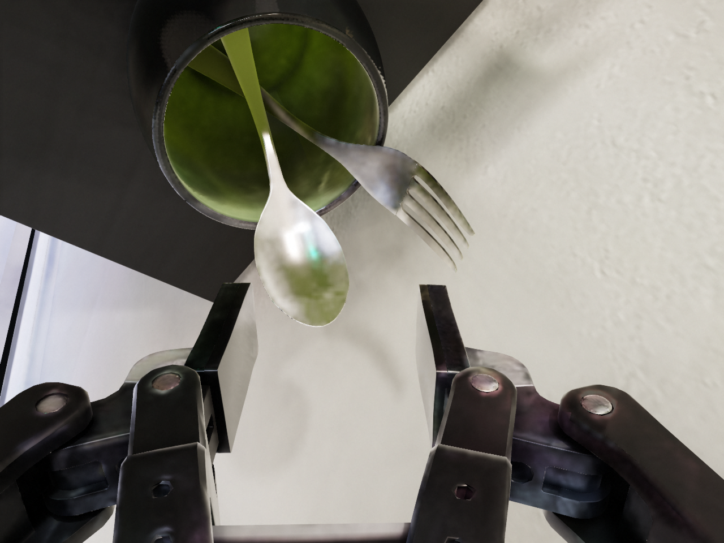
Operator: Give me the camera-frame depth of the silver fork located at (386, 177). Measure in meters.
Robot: 0.237 meters, roughly.
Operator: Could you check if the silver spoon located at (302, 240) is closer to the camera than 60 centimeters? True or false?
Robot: true
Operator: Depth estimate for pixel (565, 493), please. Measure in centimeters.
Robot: Its depth is about 10.7 centimeters.
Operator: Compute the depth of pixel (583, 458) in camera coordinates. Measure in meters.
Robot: About 0.101 meters from the camera.
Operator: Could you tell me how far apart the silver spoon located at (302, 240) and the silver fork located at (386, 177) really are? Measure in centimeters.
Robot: Around 4.3 centimeters, point to point.
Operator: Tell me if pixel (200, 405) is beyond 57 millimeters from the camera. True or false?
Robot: true
